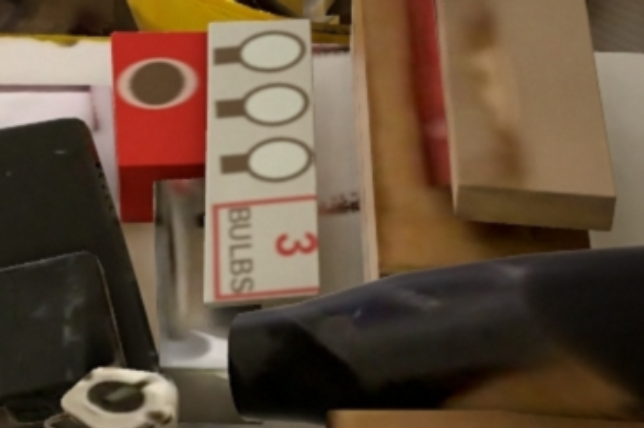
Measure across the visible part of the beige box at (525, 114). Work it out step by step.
Real size ≈ 6.6 cm
Opposite edges: (445, 122), (601, 108)
Size in the image = sqrt((601 - 445)^2 + (122 - 108)^2) = 157 px
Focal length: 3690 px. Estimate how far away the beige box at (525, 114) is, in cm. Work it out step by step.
Depth = focal length * real size / size in the image = 3690 * 6.6 / 157 = 155.1 cm
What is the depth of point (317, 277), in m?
1.607
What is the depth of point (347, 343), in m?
1.528
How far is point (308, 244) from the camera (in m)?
1.619
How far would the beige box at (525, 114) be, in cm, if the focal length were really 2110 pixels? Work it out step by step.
Depth = focal length * real size / size in the image = 2110 * 6.6 / 157 = 88.7 cm
